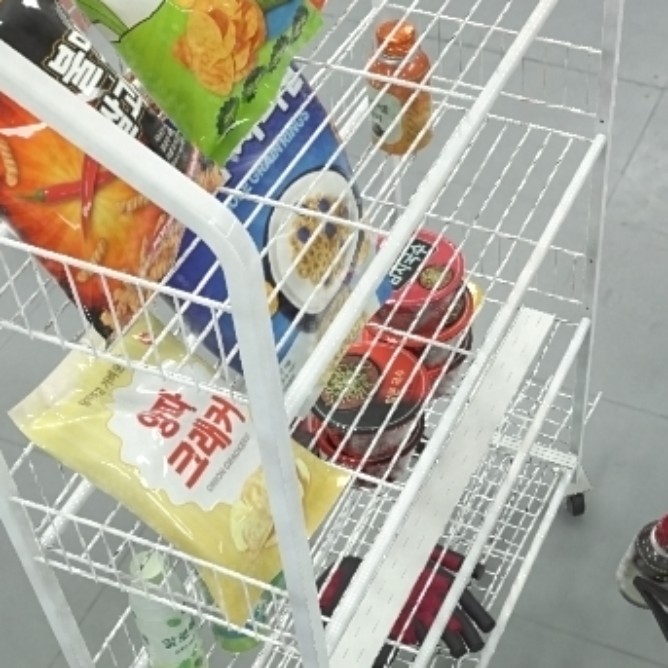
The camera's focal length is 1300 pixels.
direct distance the green snack bag @ (205, 51)–pixel (633, 367) ... 49 in
distance camera to the green snack bag @ (205, 51) ... 36 in
pixel (59, 24) to the snack rack @ (129, 168) dist ... 9 in
distance from camera to pixel (59, 24) ... 32 in
distance camera to pixel (195, 495) ... 38 in
